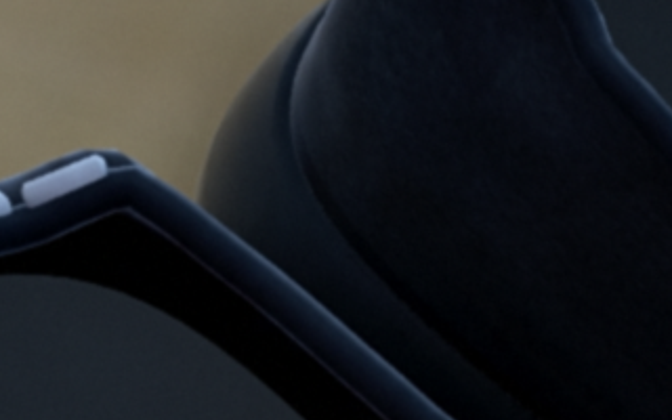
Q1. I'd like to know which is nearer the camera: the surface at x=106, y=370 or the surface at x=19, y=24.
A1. surface at x=106, y=370

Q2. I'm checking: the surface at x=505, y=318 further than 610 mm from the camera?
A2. no

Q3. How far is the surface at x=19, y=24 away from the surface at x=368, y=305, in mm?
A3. 94

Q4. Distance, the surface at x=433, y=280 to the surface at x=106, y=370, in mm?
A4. 40

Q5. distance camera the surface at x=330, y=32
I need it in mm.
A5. 292

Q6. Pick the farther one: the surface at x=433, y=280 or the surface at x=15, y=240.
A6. surface at x=433, y=280

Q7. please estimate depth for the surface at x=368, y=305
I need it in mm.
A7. 291

